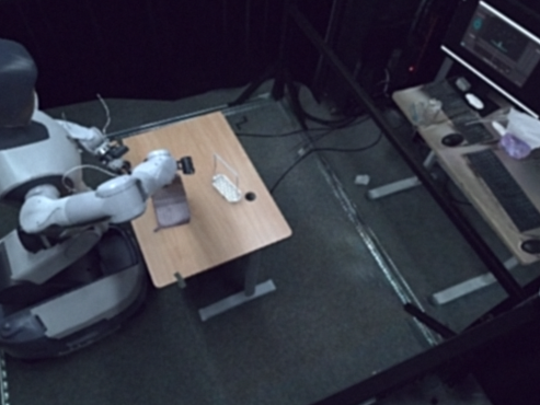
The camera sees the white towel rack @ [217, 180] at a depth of 1.88 m.
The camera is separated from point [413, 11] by 2.68 m.
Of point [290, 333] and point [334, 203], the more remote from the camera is point [334, 203].
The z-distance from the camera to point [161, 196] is 1.75 m.
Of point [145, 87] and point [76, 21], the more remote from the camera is point [145, 87].
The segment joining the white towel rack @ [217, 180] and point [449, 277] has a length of 1.48 m.
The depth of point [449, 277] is 2.43 m.
